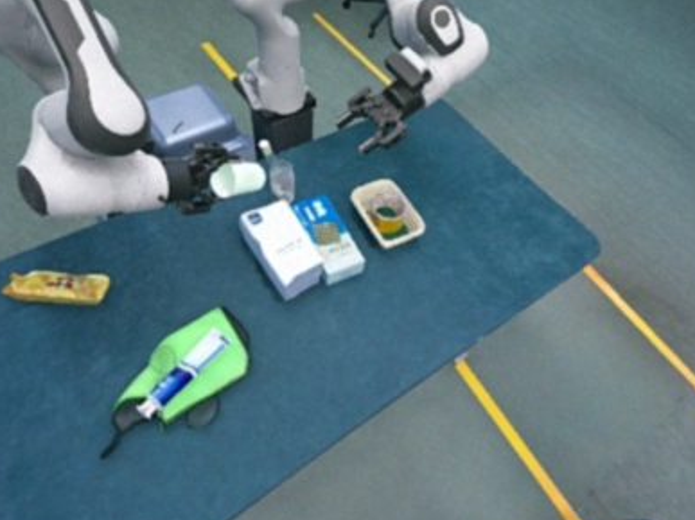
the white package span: 20.8 centimetres
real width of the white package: 12.1 centimetres
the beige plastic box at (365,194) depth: 115.2 centimetres
